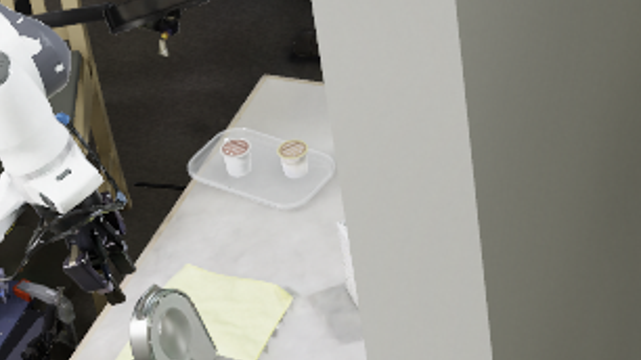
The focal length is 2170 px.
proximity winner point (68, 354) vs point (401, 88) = point (401, 88)
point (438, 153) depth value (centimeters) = 159
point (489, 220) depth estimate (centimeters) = 164
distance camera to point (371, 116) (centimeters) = 159
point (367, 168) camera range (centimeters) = 163
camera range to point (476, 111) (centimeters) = 157
